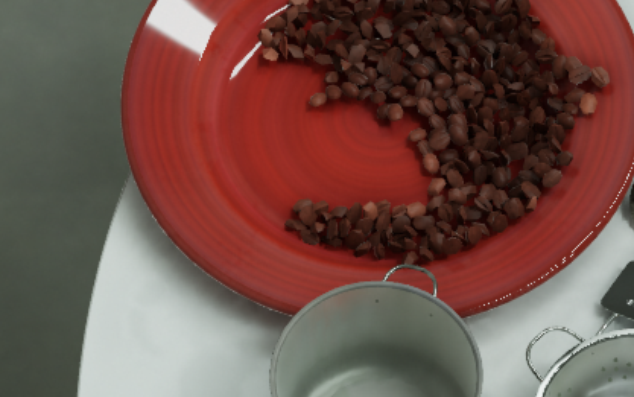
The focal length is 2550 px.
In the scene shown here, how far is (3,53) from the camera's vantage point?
85.95 inches

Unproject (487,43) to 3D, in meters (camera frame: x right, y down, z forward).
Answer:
(0.086, -0.078, 1.286)

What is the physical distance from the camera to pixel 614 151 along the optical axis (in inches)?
48.90

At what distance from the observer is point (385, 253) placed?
4.069 feet

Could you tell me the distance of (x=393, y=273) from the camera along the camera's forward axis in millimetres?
1220

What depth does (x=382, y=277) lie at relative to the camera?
1218mm

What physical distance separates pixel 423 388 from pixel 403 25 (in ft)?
0.666

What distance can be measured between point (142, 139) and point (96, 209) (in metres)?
0.854

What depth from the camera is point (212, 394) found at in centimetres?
120.9

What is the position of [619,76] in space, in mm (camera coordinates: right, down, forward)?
(150, -60, 1264)

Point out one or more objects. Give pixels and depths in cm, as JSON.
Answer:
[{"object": "grey metal container", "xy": [411, 381], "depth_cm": 120.7}]

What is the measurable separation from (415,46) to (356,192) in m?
0.085

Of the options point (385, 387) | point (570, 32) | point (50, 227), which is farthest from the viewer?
point (50, 227)

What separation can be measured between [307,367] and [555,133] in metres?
0.174

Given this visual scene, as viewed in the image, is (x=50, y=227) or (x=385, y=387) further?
(x=50, y=227)

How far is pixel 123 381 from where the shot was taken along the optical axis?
1214mm

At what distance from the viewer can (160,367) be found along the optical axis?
1.217m
